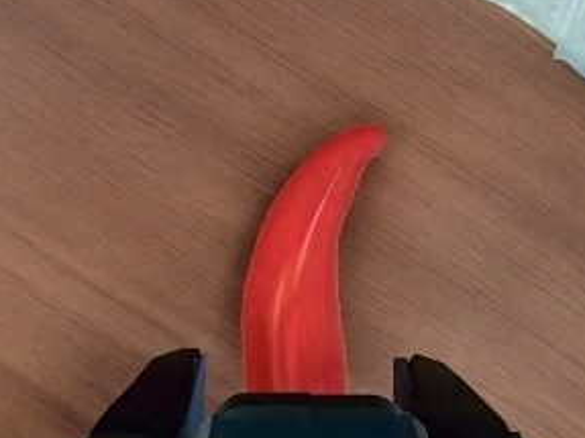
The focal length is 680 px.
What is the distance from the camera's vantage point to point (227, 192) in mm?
184

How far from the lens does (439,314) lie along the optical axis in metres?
0.195

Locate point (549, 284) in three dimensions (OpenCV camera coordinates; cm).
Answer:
(7.3, 1.9, 19.3)

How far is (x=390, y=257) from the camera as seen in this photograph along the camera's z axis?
19.0 cm

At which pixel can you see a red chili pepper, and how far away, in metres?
[306,223], 0.166 metres

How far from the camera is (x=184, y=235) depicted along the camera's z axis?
187mm

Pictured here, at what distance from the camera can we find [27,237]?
0.615 feet

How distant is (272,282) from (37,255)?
2.75 inches

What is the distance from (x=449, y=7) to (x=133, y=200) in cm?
9.6

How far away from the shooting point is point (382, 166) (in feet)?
0.596

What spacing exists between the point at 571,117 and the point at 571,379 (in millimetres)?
79

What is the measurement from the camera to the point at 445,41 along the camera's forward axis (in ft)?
0.565

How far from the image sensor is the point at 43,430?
207mm

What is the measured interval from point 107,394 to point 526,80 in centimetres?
14.8

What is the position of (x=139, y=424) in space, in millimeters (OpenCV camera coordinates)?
(-28, 37, 121)

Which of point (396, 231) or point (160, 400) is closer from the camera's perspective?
point (160, 400)

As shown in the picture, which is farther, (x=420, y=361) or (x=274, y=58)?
(x=274, y=58)

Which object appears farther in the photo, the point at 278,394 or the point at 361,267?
the point at 361,267
